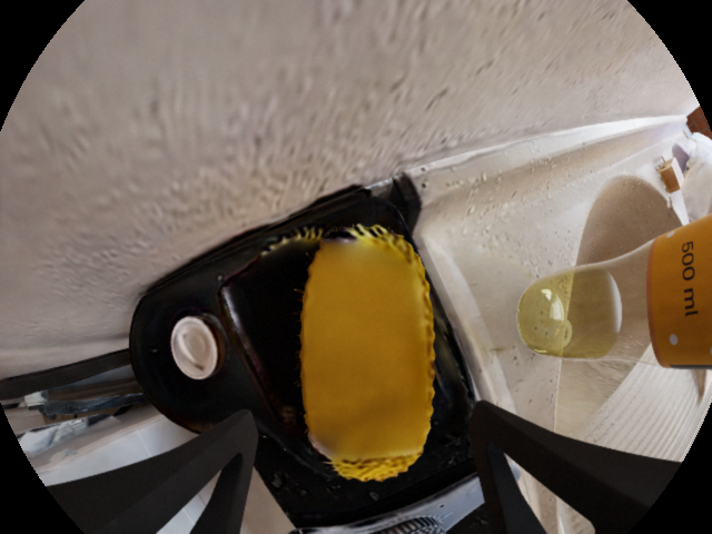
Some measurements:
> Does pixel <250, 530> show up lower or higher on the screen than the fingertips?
In the frame, pixel <250, 530> appears lower than the fingertips.
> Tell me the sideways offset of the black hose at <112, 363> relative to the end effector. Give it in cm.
It comes to 22.2 centimeters left.
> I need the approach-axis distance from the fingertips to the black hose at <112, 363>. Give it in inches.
I'd say 2.7 inches.
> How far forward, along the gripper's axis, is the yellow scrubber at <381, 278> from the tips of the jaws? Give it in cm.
I'd say 4.5 centimeters.
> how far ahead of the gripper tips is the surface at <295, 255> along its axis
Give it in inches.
3.3 inches more.
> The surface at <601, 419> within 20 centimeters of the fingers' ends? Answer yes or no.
No.
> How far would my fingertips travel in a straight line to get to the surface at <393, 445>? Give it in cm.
I estimate 3.5 centimeters.
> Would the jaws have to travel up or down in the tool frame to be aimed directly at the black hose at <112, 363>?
You'd move down.
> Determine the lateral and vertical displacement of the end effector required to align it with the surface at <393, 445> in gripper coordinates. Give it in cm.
Go 1.3 centimeters right and 2.9 centimeters down.
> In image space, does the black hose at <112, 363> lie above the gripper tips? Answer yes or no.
Yes.
